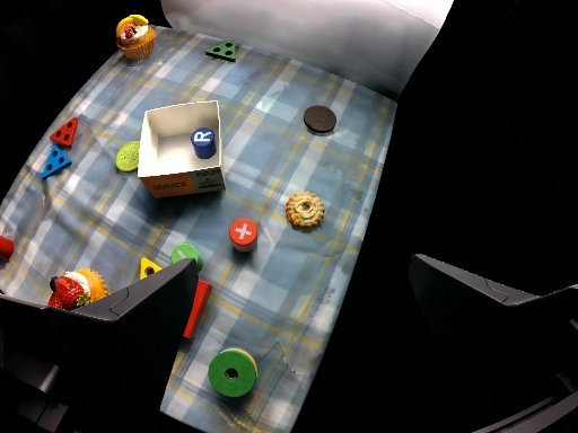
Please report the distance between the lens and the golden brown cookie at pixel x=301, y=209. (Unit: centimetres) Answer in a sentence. The estimated depth of the golden brown cookie at pixel x=301, y=209 from the camera is 31.7 cm.
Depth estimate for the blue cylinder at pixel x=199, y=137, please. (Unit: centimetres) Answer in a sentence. The distance between the lens and the blue cylinder at pixel x=199, y=137 is 31.0 cm.
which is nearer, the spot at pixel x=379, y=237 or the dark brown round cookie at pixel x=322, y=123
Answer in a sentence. Of the two, the spot at pixel x=379, y=237 and the dark brown round cookie at pixel x=322, y=123, the one nearest the camera is the dark brown round cookie at pixel x=322, y=123.
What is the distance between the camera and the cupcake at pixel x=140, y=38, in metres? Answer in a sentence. The camera sees the cupcake at pixel x=140, y=38 at a depth of 0.352 m.
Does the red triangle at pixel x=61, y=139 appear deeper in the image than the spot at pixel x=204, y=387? yep
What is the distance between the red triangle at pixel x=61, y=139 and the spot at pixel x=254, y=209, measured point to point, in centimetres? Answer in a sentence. The real-world distance between the red triangle at pixel x=61, y=139 and the spot at pixel x=254, y=209 is approximately 31.1 cm.
